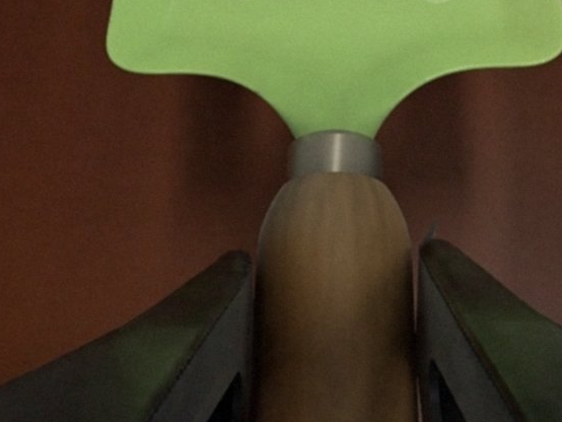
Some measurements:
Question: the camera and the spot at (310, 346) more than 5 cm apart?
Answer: yes

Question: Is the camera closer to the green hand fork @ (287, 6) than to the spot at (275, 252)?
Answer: no

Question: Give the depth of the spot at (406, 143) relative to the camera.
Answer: Roughly 20.3 cm from the viewpoint.

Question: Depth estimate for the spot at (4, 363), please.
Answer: The depth is 19.6 cm.

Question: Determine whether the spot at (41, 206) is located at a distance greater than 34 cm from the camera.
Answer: no

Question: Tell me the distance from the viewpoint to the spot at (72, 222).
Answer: The spot at (72, 222) sits about 20.7 cm away.

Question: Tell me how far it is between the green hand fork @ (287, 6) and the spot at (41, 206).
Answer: ~10.5 cm

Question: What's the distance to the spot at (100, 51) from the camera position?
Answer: Approximately 22.5 cm.

